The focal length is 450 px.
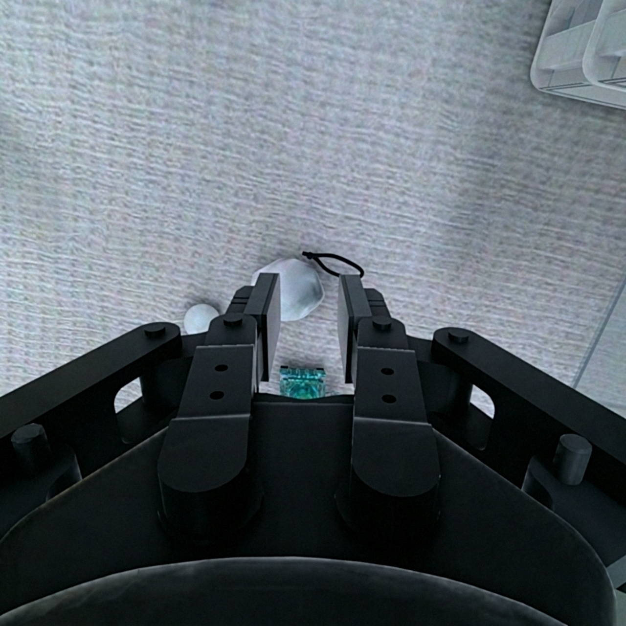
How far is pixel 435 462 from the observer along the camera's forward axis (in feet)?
0.202

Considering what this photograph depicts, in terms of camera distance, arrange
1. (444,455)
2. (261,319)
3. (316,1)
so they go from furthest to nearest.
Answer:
(316,1)
(261,319)
(444,455)

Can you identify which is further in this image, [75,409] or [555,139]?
[555,139]

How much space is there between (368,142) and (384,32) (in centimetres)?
5.8

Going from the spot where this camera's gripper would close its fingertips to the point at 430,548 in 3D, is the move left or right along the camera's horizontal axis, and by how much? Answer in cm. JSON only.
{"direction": "right", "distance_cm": 1.7}

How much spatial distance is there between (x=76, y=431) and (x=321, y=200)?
0.227 metres

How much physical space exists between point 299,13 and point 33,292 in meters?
0.256

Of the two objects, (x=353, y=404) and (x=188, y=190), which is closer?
(x=353, y=404)

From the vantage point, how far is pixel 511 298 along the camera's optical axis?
309mm

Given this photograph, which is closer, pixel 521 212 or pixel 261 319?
pixel 261 319

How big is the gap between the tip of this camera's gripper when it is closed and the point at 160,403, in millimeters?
61

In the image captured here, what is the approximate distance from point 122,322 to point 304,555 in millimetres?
307

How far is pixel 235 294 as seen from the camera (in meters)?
0.146

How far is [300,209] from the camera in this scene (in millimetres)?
290

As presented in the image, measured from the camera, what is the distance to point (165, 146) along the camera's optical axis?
0.913ft

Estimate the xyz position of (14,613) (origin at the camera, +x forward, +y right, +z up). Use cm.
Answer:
(3.1, -2.1, -2.1)

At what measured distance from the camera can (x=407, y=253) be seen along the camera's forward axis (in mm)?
300

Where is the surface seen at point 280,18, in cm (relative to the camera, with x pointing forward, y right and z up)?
(24.9, -1.8, 16.3)

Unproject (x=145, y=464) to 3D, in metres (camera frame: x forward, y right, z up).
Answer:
(0.072, -0.027, -0.024)

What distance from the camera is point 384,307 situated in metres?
0.138

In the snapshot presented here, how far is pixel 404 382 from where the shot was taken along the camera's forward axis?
8.4cm

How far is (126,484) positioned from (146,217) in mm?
259

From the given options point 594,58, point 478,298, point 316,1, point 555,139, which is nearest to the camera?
point 594,58

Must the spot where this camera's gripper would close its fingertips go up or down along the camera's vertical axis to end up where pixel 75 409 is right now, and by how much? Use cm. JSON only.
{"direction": "down", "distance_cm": 2.1}

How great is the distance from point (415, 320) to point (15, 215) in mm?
281

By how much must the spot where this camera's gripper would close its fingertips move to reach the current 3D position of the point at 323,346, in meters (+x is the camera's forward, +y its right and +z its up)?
(0.176, 0.009, -0.026)

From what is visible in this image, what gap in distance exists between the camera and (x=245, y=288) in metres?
0.151
